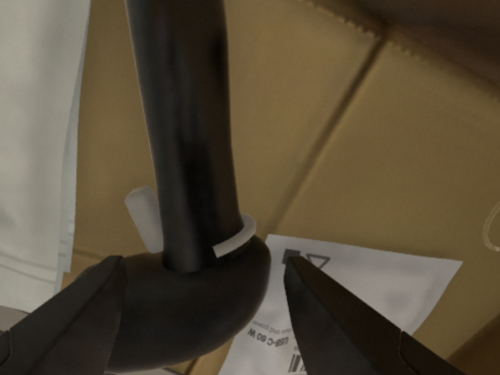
**The thin translucent ring: how far in front of the fingers, along the direction the hand points, in centimetres? Tell me briefly.**
About 6.0 centimeters.

**Tell me if the thin translucent ring is further right than the fingers. (Y/N)**
Y

**Does reaching the spot at pixel column 465, row 252 mean moving the hand left or right? Tell me briefly.**
I'd say right.

**The spot at pixel column 465, row 252 — how far ahead of the fingertips along the approach axis, in centimetres? Tell me briefly.**
The spot at pixel column 465, row 252: 6.3 centimeters.

**Estimate depth: the black handheld scanner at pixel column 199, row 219. (in centimetres) Tell me briefly.**
It's about 12.6 centimeters away.

**What's the lateral misalignment of the black handheld scanner relative to the jaws, in centimetres? Tell me briefly.**
From here, 0.2 centimeters to the left.

